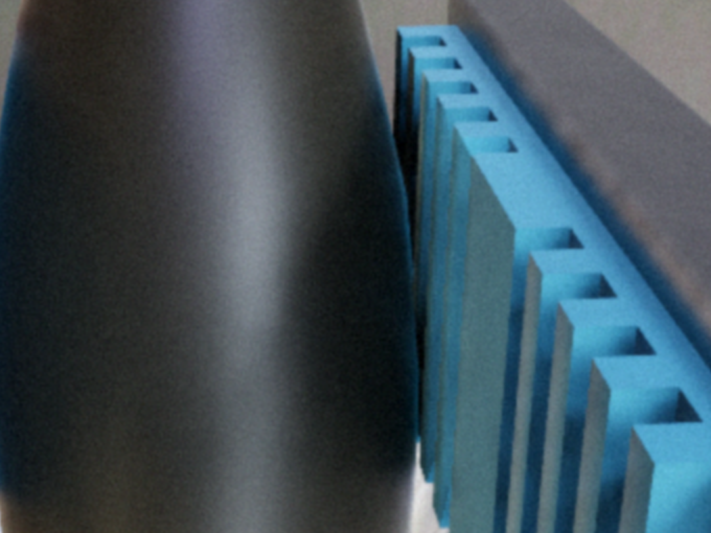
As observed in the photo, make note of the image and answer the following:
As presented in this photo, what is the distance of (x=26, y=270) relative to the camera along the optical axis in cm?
6.9

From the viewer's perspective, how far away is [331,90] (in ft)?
0.230

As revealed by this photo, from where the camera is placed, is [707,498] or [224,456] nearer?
[707,498]

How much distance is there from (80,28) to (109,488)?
0.022 m

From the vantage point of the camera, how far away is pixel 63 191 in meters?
0.067

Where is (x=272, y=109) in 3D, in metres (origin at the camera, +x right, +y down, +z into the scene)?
(-0.004, -0.007, 0.068)

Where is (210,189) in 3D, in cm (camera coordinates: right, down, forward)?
(-0.7, -0.4, 6.6)

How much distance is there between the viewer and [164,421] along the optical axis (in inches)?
2.58

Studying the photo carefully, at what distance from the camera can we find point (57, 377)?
6.7 centimetres

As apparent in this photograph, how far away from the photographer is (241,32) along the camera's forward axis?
6.8 cm

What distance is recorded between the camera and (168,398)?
0.215 feet

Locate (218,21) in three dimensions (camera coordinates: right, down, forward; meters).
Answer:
(-0.006, -0.011, 0.068)

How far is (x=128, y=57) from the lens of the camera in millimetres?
67

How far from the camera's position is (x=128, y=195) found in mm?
66

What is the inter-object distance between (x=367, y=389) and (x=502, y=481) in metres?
0.014

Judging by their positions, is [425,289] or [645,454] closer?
[645,454]

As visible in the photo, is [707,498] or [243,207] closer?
[707,498]
